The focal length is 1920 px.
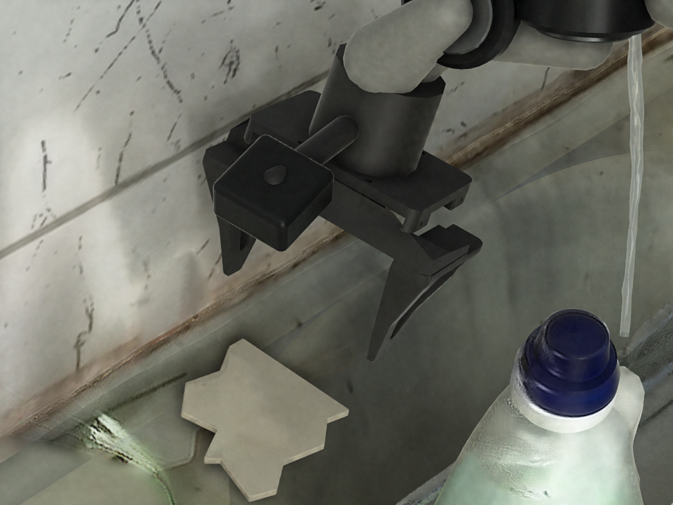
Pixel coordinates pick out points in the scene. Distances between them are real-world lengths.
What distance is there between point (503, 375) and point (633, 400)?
31.3 centimetres

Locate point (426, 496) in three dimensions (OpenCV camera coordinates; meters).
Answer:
(0.050, 0.135, 1.067)

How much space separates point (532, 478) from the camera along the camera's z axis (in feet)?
3.010

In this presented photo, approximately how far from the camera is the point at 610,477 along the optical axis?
93.7 centimetres

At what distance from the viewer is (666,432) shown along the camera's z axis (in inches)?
45.15

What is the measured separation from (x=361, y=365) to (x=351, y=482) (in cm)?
7.5

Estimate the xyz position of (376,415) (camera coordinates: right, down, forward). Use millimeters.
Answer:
(24, 99, 1165)

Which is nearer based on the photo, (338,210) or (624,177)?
(338,210)

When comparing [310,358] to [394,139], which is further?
[310,358]

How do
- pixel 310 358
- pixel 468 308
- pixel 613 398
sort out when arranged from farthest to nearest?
pixel 468 308
pixel 310 358
pixel 613 398

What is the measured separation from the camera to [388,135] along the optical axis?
0.927m

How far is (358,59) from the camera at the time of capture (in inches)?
35.90

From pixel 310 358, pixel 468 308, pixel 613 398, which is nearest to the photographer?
pixel 613 398

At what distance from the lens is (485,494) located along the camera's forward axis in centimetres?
93.4

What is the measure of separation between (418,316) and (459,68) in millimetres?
298

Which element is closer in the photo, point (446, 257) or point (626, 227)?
point (446, 257)

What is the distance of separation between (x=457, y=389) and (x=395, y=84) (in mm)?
351

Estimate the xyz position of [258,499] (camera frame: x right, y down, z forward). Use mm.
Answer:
(-42, 133, 1036)

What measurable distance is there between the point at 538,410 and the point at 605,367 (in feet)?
0.121

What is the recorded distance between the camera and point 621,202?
123.8 centimetres

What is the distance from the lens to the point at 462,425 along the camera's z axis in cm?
123.0

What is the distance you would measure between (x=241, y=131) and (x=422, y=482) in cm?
32.8

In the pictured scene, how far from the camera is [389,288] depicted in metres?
0.943
